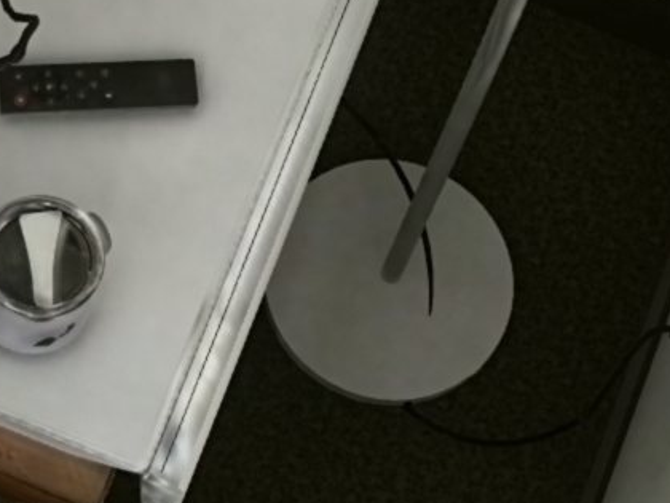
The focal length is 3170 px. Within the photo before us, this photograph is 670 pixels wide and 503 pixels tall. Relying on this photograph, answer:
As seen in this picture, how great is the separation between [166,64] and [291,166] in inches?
4.93

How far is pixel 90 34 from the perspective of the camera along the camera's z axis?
2441 millimetres

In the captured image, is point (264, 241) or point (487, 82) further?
point (487, 82)

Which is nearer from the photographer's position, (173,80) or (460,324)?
(173,80)

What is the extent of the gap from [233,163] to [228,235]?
59 millimetres

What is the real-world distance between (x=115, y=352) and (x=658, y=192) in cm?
99.9

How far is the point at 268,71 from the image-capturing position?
245.5cm

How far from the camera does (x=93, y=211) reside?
94.27 inches

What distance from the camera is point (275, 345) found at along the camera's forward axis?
3.10 meters

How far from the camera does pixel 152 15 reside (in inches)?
96.62

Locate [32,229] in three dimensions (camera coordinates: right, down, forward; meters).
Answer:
(-0.217, -0.016, 2.276)

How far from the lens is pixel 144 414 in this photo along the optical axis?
2.35 m

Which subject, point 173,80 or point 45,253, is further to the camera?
point 173,80

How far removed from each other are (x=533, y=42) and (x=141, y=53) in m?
0.89

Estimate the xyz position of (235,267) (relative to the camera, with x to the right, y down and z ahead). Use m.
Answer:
(-0.076, 0.012, 2.410)

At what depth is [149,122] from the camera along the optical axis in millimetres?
2425

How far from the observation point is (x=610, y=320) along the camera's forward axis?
3.17 metres
